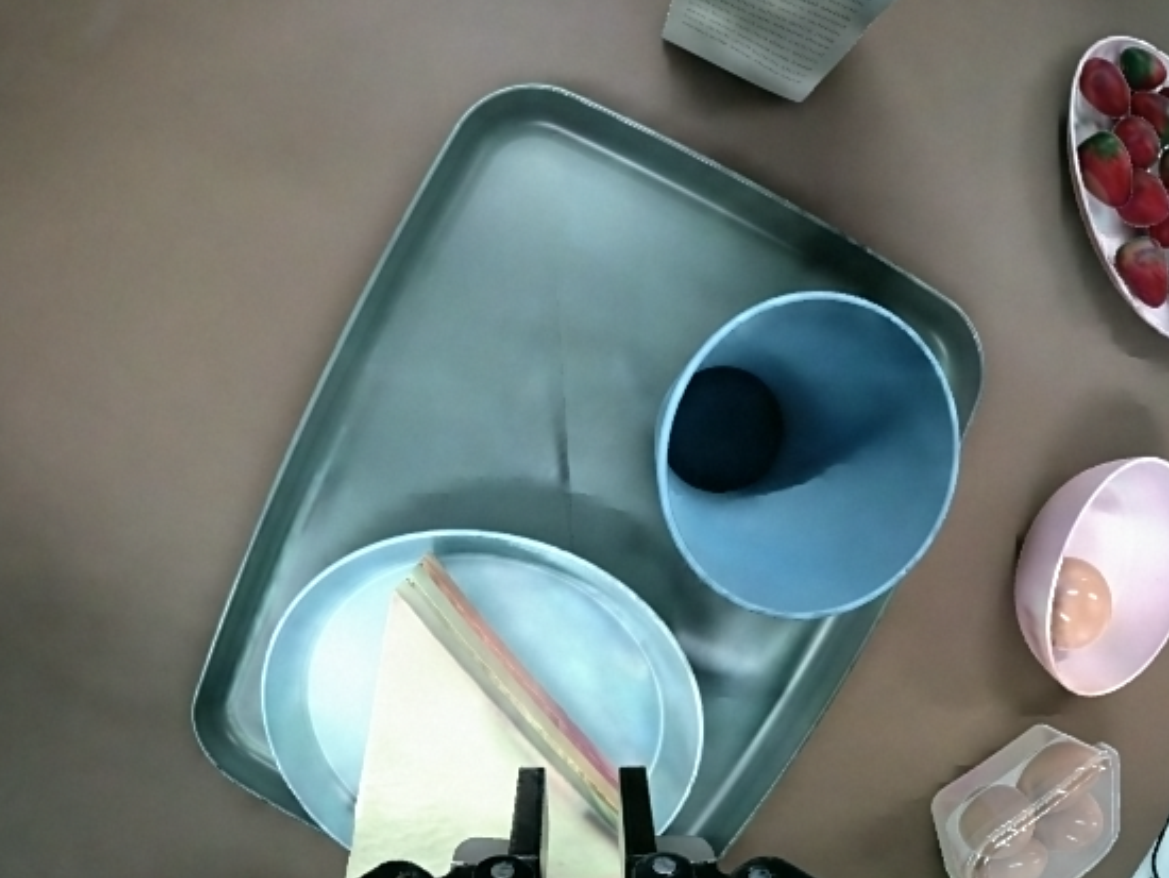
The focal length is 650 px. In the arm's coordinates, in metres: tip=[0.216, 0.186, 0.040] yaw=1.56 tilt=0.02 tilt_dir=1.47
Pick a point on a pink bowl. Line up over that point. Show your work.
Pink bowl: pixel (1142, 534)
Going straight down, the gripper lands at: (576, 652)
Offset right in the picture ≈ 0.305 m
Offset up in the picture ≈ 0.023 m
Picture right, in the arm's axes = (cos(yaw), sin(yaw)) = (cos(1.56), sin(1.56)) = (0.011, 1.000)
Picture up, in the arm's axes = (-sin(yaw), cos(yaw)) = (-1.000, 0.011)
Move = offset right * picture right + offset up * picture up = 0.305 * (0.011, 1.000) + 0.023 * (-1.000, 0.011) = (-0.020, 0.305) m
Goal = tip + move = (0.216, 0.186) + (-0.020, 0.305) = (0.196, 0.491) m
Distance to move = sqrt((-0.020)^2 + 0.305^2) = 0.306 m
Lined up to begin with (within 0.02 m)? 0.306 >= 0.02, so no
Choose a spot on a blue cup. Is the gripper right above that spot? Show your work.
Blue cup: pixel (766, 439)
Going straight down, the gripper lands at: (576, 652)
Offset right in the picture ≈ 0.076 m
Offset up in the picture ≈ 0.087 m
Picture right, in the arm's axes = (cos(yaw), sin(yaw)) = (cos(1.56), sin(1.56)) = (0.011, 1.000)
Picture up, in the arm's axes = (-sin(yaw), cos(yaw)) = (-1.000, 0.011)
Move = offset right * picture right + offset up * picture up = 0.076 * (0.011, 1.000) + 0.087 * (-1.000, 0.011) = (-0.086, 0.077) m
Goal = tip + move = (0.216, 0.186) + (-0.086, 0.077) = (0.130, 0.263) m
Distance to move = sqrt((-0.086)^2 + 0.077^2) = 0.115 m
Lined up (within 0.02 m)? 0.115 >= 0.02, so no
